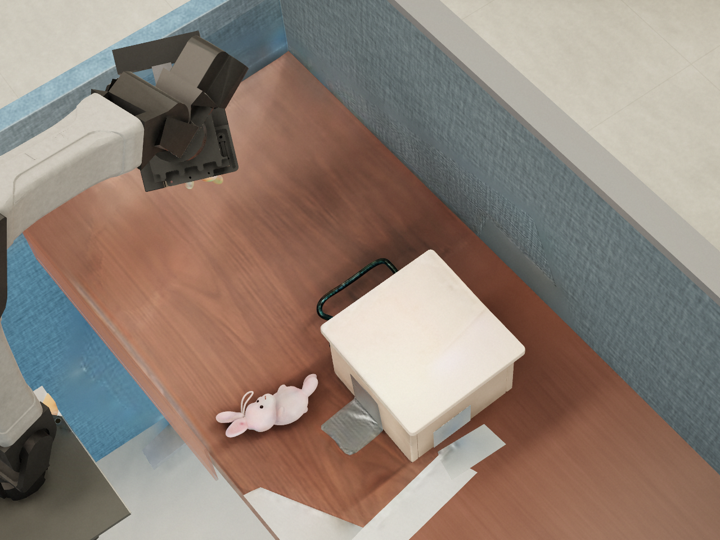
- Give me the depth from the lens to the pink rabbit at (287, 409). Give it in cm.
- 152 centimeters
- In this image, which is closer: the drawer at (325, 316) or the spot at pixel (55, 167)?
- the spot at pixel (55, 167)
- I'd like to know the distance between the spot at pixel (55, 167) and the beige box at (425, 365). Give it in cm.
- 44 centimeters
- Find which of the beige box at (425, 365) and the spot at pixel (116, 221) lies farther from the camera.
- the spot at pixel (116, 221)
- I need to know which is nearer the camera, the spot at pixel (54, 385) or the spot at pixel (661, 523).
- the spot at pixel (661, 523)
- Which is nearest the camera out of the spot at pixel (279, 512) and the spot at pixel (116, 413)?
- the spot at pixel (279, 512)
